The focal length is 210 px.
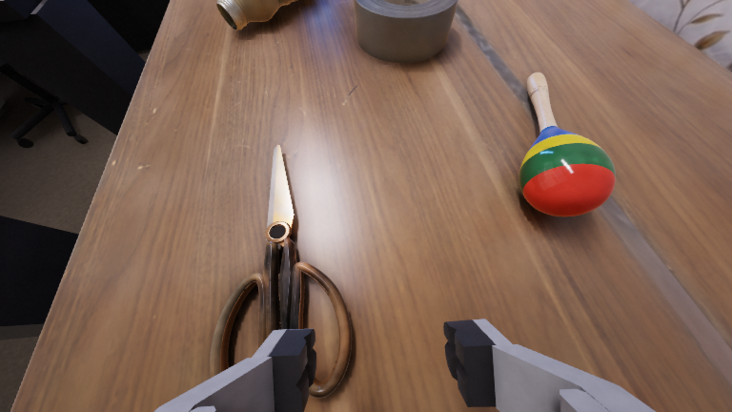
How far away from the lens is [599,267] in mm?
171

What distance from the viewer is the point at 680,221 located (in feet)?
0.605

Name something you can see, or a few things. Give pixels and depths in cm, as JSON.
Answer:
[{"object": "maraca", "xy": [550, 175], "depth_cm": 15.6}]

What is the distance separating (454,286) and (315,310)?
0.110 meters

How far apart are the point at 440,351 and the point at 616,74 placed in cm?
38.8

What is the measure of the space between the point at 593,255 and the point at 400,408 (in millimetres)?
192

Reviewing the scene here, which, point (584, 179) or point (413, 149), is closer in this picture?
point (584, 179)

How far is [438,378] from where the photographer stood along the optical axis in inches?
5.67

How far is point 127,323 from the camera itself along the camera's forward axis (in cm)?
16.3

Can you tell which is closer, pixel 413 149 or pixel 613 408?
pixel 613 408

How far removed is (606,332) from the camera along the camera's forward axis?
0.152m

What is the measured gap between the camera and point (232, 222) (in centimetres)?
19.6

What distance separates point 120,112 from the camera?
1.801 feet

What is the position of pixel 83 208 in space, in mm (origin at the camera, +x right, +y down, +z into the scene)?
(-1592, 13, 1196)

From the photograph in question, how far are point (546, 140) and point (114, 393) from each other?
1.213 ft

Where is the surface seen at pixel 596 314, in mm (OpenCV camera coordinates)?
(170, 80, 157)

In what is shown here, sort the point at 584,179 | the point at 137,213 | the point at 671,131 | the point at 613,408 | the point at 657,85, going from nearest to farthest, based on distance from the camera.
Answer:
the point at 613,408 < the point at 584,179 < the point at 137,213 < the point at 671,131 < the point at 657,85

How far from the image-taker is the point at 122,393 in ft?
0.477
